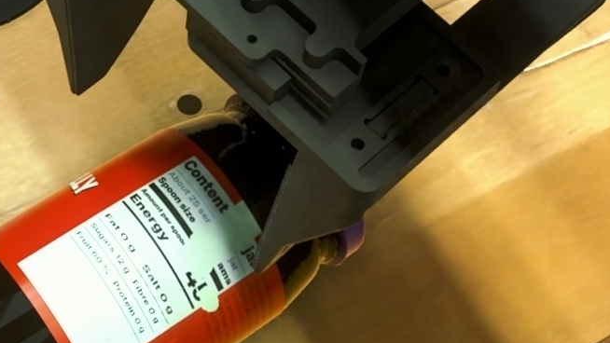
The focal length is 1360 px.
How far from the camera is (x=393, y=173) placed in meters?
0.310

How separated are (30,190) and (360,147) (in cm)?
20.0

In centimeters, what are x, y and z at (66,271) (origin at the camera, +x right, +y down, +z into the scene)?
(-6.9, 2.9, 39.4)

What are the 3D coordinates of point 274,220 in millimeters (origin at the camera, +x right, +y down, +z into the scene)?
(-8, 13, 351)

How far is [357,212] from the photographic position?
0.316 meters

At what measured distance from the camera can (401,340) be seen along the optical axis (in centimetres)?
47.2

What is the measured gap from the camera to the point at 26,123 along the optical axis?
1.623 ft

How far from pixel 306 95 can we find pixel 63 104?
20.7cm

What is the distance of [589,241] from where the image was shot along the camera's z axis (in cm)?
49.7

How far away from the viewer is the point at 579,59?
1.748ft

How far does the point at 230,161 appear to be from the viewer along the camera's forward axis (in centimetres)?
41.7

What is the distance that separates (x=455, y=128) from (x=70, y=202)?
0.454 ft

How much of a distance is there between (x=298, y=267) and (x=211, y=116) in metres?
0.056

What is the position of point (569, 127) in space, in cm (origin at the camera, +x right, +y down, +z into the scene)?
(10.0, -1.7, 51.8)

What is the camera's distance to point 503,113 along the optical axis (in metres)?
0.518

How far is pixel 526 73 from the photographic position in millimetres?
527
